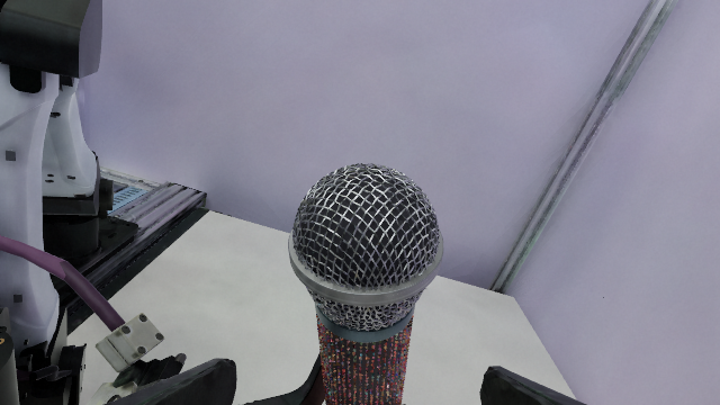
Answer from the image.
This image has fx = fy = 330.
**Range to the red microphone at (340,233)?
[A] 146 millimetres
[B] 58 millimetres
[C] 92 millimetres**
C

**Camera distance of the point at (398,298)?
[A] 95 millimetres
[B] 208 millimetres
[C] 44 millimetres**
A

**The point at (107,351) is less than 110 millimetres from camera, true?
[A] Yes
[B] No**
B

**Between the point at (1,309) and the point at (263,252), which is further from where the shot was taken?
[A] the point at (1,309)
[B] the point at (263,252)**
B

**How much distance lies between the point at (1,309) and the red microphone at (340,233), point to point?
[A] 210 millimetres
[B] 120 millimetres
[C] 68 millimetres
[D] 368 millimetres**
A

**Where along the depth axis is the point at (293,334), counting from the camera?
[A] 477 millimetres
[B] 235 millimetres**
A

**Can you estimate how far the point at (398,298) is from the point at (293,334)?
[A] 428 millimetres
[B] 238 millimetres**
A

